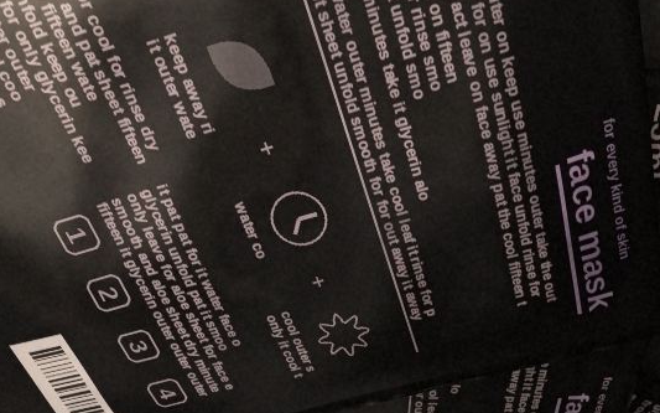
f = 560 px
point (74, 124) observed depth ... 12 cm
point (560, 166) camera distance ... 12 cm
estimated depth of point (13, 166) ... 12 cm
